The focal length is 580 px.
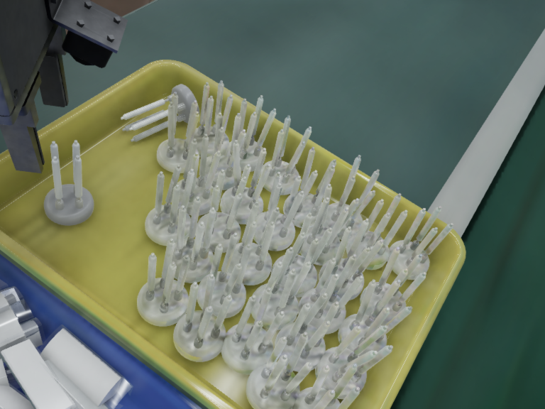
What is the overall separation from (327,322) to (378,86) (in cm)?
39.5

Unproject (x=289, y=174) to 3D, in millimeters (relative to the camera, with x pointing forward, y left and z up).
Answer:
(515, -15, 27)

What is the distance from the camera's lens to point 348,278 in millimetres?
439

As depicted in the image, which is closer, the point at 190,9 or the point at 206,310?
the point at 206,310

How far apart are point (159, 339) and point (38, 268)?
0.307ft

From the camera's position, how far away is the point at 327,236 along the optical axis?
1.359 feet

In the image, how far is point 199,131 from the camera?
518 millimetres

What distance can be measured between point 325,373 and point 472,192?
1.083ft

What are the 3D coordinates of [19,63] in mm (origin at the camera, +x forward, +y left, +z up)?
(257, 112, 63)

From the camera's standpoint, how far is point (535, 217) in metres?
0.75

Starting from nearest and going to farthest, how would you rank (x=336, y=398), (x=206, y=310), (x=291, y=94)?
(x=206, y=310) → (x=336, y=398) → (x=291, y=94)

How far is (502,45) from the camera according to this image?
0.81m

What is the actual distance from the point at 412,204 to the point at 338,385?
193 millimetres

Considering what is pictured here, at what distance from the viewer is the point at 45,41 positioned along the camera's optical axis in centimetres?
28.7

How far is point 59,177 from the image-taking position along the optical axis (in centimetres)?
41.1

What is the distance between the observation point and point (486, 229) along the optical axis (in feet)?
2.34

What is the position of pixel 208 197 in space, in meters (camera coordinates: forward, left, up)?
(0.475, 0.053, 0.006)

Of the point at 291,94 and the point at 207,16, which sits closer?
the point at 291,94

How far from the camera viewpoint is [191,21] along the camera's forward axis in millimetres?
680

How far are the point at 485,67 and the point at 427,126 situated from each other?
0.18 m

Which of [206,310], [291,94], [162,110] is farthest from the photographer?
[291,94]

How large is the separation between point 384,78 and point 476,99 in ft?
0.40

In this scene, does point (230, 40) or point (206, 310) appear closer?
point (206, 310)
